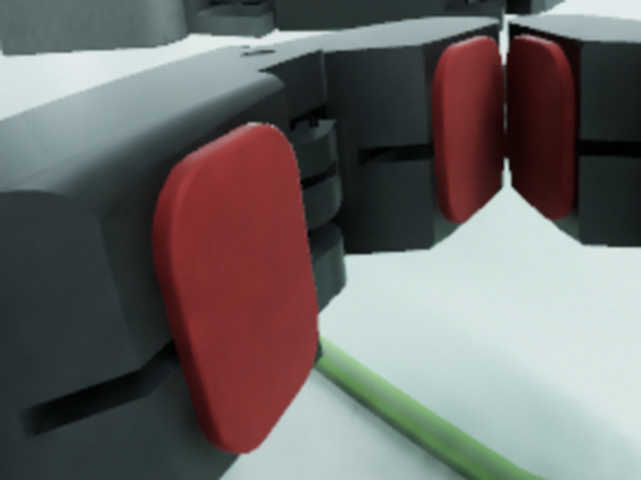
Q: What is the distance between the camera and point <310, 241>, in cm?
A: 11.7cm
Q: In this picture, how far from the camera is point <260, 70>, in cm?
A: 9.0cm
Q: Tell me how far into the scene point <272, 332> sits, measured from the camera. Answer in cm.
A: 7.9cm
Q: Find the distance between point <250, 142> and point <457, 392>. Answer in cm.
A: 12.1cm
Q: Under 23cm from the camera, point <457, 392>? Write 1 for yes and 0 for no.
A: 1
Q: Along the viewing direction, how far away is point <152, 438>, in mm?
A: 64mm
